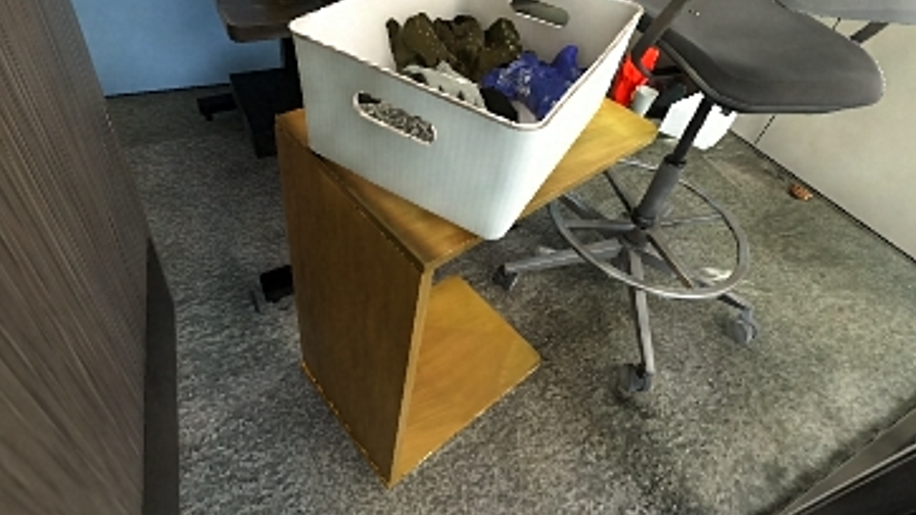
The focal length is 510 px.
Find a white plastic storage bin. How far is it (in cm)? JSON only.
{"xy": [508, 157], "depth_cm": 46.3}
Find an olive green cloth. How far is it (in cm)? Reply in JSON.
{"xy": [422, 49], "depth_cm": 71.4}
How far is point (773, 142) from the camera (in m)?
2.062
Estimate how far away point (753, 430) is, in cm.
116.9
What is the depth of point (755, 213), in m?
1.796
